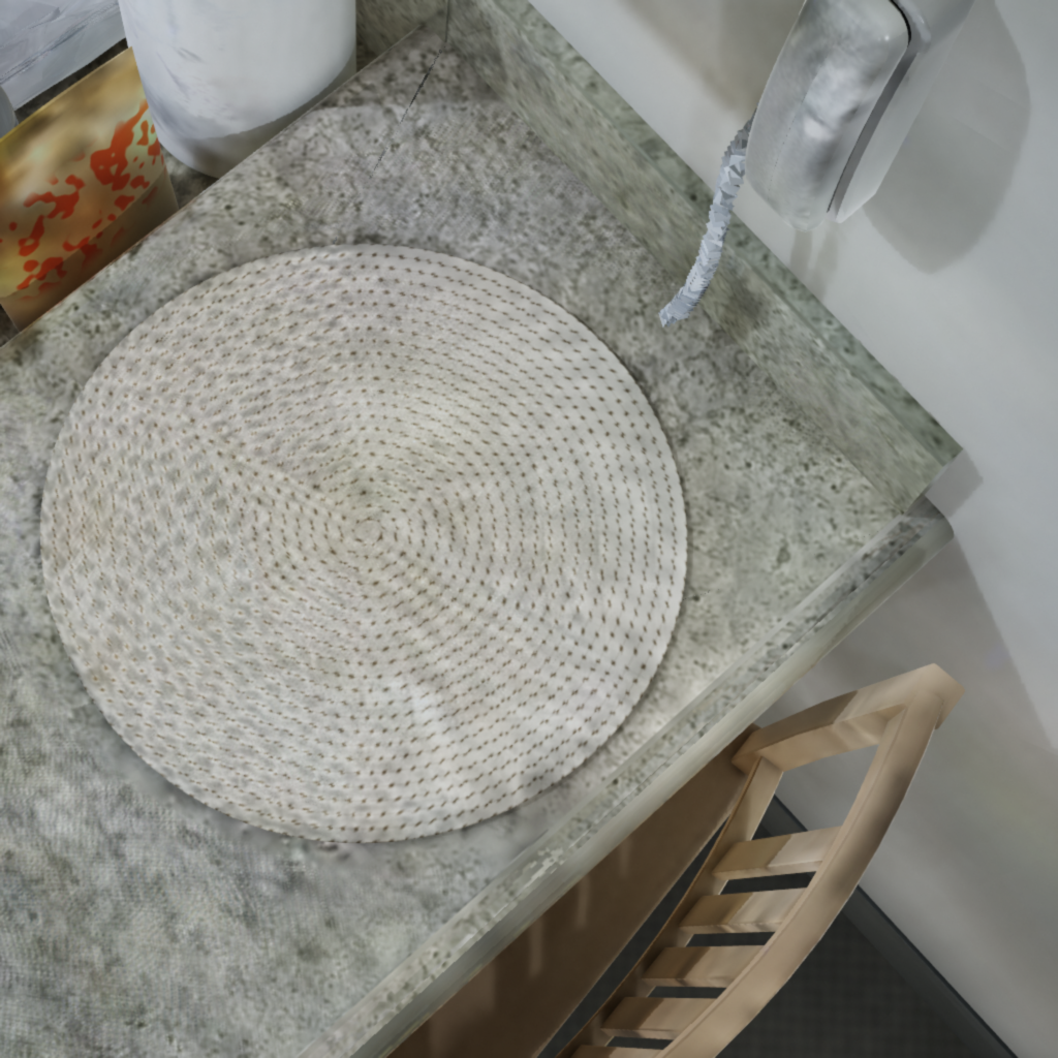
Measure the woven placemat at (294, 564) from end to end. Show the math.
Actual span ≈ 40.8 cm
Edges: (62, 642), (667, 441)
Span in the image = √((667 − 62)² + (642 − 441)²) = 638 px
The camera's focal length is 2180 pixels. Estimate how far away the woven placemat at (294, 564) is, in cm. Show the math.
Distance from the camera = focal length × actual span ÷ span in the image = 2180 × 40.8 ÷ 638 = 139.4 cm
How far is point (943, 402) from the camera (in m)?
1.315
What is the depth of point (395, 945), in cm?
132.5
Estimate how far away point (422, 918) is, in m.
1.331
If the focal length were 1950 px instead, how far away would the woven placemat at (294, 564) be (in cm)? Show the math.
Distance from the camera = focal length × actual span ÷ span in the image = 1950 × 40.8 ÷ 638 = 124.7 cm
